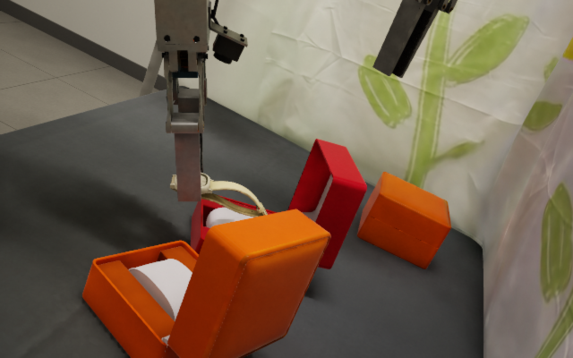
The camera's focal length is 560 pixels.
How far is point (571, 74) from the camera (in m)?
0.680
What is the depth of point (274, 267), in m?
0.372
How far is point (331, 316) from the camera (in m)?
0.581
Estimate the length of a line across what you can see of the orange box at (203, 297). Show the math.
True size ~ 17.3 cm
Endpoints: (105, 325), (317, 266)
Size in pixels = sqrt((317 - 105)**2 + (325 - 266)**2) = 220 px
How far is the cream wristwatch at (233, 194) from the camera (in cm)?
56.0
